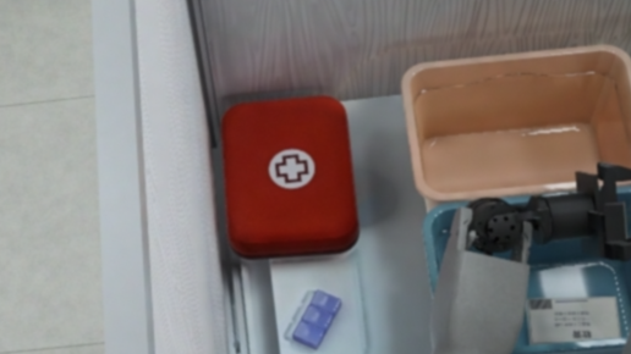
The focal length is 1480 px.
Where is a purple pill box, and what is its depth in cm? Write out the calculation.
Pixel: (322, 315)
Opposite edges: (303, 345), (330, 294)
Span in the image = sqrt((330 - 303)**2 + (345 - 294)**2) = 58 px
Real span ~ 8.5 cm
Depth = focal length * real span / span in the image = 1480 * 8.5 / 58 = 216.9 cm
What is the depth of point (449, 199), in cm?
200.0
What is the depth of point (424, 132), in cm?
222.3
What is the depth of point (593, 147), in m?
2.20
